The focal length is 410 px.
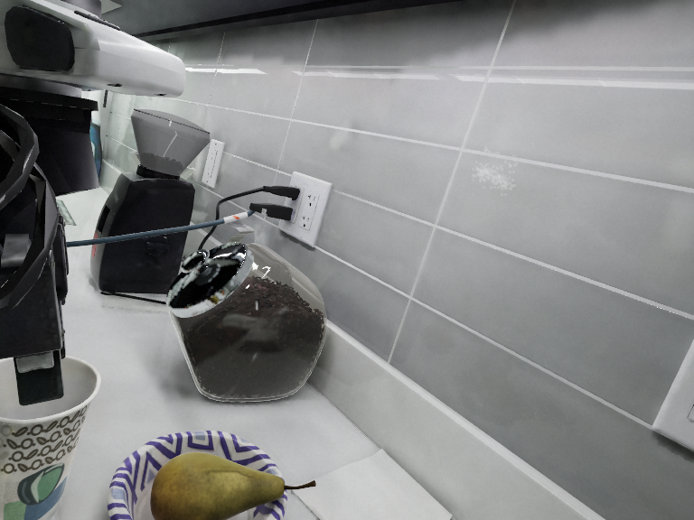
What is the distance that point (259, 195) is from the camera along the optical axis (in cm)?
86.1

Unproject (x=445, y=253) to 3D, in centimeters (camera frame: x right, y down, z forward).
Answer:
(12.7, -0.9, 52.8)

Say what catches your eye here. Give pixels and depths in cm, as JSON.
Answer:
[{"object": "coffee grinder", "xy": [160, 192], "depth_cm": 77.0}, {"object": "green pear", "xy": [207, 478], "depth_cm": 34.1}]

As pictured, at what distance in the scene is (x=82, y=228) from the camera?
110.2cm

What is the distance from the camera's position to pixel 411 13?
1.982 ft

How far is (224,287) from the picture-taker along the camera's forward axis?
502mm

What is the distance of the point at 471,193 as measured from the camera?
50.9cm

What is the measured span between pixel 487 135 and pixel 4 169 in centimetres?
46.6

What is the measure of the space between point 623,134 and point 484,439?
34.7 cm

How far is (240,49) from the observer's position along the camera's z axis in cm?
97.8

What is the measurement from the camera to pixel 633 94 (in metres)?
0.395

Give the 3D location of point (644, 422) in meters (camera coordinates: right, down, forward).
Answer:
(0.266, 0.146, 0.366)

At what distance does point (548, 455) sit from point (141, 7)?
137.1 centimetres

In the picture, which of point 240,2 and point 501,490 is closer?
point 501,490

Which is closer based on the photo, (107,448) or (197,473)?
(197,473)

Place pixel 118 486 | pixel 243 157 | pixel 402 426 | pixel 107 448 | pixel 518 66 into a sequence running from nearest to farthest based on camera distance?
pixel 118 486 < pixel 107 448 < pixel 518 66 < pixel 402 426 < pixel 243 157

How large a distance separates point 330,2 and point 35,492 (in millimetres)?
752

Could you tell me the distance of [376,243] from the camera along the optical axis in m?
0.615
